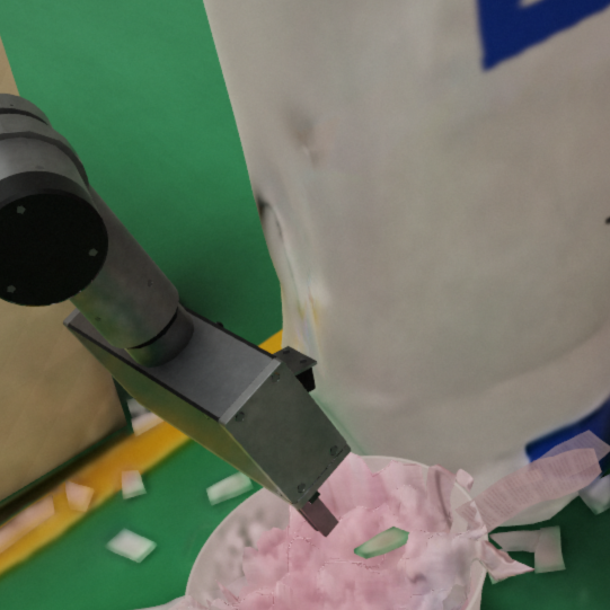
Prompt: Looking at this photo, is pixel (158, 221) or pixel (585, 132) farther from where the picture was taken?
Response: pixel (158, 221)

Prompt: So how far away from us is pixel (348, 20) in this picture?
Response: 582 millimetres

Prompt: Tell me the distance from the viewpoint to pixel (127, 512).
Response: 1020 millimetres

